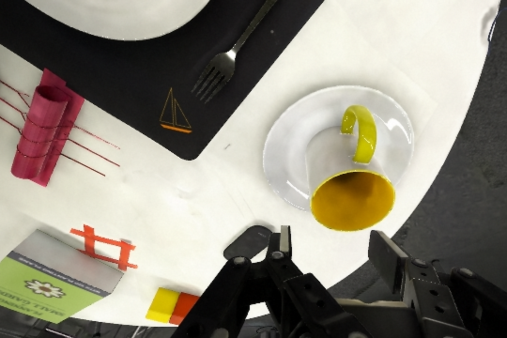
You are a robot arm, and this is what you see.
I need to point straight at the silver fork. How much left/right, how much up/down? Left by 0.097 m; up by 0.149 m
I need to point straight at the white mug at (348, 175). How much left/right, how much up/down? Right by 0.056 m; up by 0.017 m
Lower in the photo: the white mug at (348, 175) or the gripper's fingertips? The gripper's fingertips
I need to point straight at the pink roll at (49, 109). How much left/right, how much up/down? Left by 0.298 m; up by 0.101 m
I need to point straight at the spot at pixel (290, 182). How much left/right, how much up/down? Left by 0.023 m; up by 0.003 m
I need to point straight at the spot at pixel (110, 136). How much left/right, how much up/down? Left by 0.265 m; up by 0.069 m
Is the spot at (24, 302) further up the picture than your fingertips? No
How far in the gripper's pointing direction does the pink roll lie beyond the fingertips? 0.105 m
